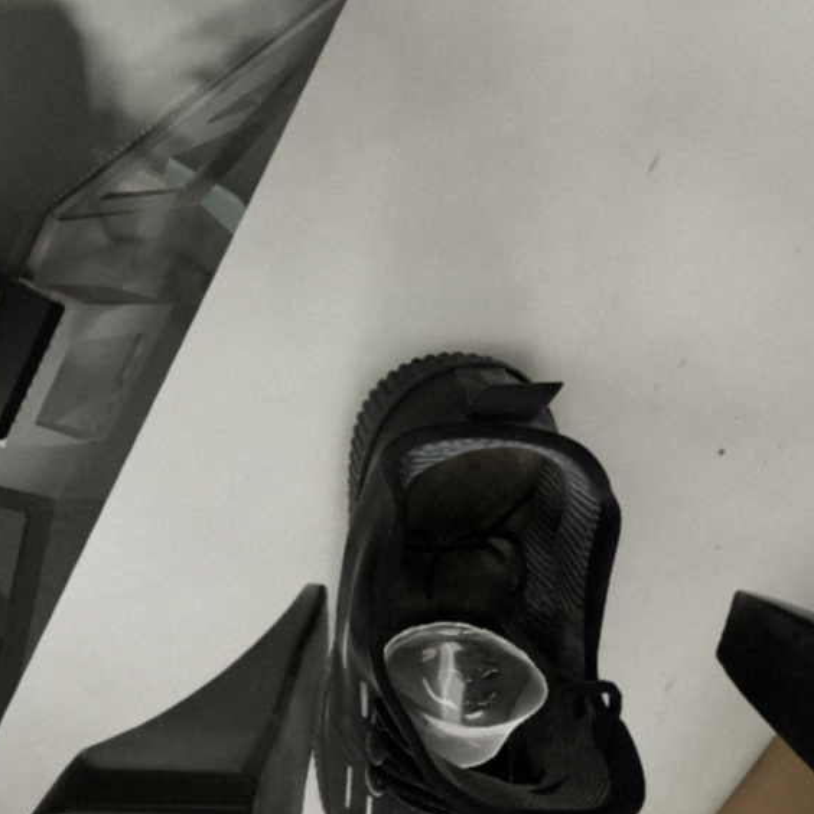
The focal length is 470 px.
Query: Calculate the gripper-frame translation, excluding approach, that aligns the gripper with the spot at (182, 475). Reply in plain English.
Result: Centering the claw on the spot at (182, 475) means moving it 12.4 centimeters to the left and 0.5 centimeters up.
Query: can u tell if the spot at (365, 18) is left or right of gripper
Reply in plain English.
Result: Measured against the claw, the spot at (365, 18) lies left.
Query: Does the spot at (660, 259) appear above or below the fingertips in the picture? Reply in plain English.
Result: In the picture, the spot at (660, 259) is above the fingertips.
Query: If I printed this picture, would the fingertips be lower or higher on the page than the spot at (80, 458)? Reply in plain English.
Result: The fingertips are lower in the picture.
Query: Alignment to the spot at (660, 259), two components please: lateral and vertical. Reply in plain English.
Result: The sideways and vertical offset from the gripper's axis to the spot at (660, 259) is 8.9 centimeters to the right and 9.8 centimeters up.
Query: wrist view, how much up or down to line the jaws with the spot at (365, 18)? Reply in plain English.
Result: The up/down offset of the spot at (365, 18) from the tool axis, in the gripper's frame, is 19.0 centimeters up.
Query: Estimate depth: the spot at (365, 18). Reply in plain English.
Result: From the lens, the spot at (365, 18) is about 19.1 centimeters away.
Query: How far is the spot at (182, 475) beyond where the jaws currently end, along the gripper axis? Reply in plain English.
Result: Only counting the approach direction, the spot at (182, 475) is forward of the fingertip plane by 10.3 centimeters.
